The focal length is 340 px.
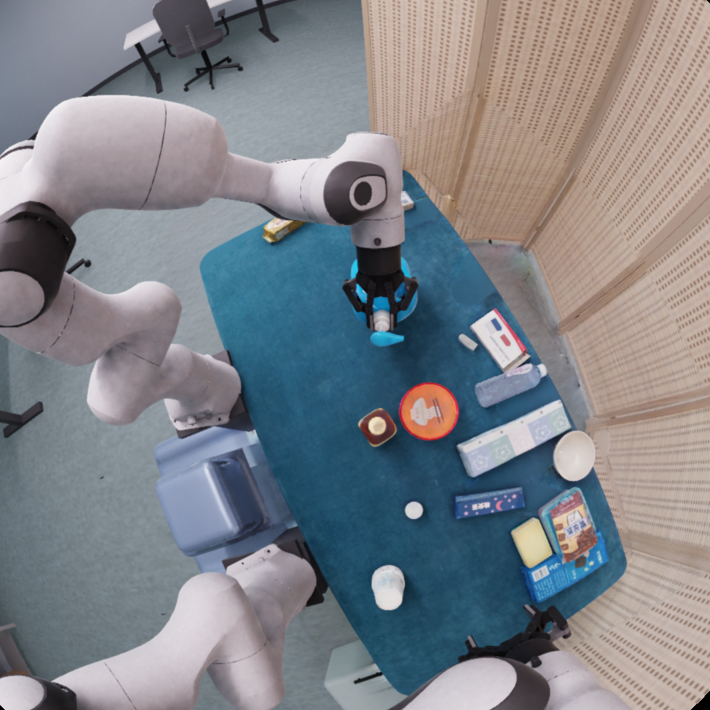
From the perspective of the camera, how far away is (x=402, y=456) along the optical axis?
0.760 m

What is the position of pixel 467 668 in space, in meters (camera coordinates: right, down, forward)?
(0.083, 0.227, 0.166)

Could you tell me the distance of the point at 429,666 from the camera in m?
0.603

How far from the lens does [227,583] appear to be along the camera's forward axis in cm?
38.7

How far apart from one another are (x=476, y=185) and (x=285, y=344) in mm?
1058

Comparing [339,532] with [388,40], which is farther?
[388,40]

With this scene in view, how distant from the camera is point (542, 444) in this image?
0.738 meters

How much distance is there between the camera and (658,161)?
63.5 cm

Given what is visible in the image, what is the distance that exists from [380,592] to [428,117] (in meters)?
1.485

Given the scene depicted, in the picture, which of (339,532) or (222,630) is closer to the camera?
(222,630)

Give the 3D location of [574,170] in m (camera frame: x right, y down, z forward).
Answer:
(0.901, -0.741, 1.060)

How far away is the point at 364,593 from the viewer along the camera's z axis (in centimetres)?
67.7

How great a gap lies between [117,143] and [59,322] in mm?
228

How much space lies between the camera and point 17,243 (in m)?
0.154

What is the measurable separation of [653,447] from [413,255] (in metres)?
1.110

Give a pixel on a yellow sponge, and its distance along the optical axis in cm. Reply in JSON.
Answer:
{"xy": [524, 537], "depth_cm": 65.6}

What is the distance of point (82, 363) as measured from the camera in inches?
14.13

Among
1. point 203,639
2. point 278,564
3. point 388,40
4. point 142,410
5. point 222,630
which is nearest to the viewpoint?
point 203,639
